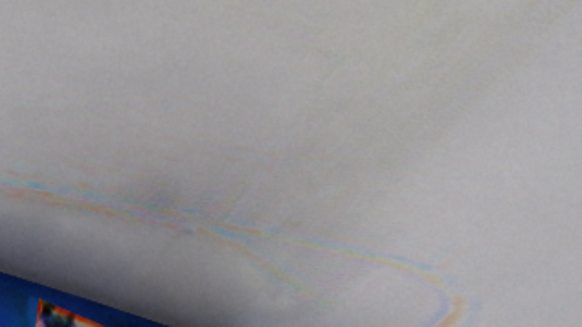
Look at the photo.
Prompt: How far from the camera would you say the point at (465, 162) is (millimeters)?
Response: 554 mm, roughly.

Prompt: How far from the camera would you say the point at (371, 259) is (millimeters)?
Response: 620 mm, roughly.

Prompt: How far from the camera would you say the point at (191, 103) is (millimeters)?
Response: 523 mm, roughly.

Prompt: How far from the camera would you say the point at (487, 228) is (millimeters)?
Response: 597 mm, roughly.

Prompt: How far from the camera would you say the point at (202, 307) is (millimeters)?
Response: 659 mm, roughly.

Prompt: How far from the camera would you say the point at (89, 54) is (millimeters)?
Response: 498 mm, roughly.

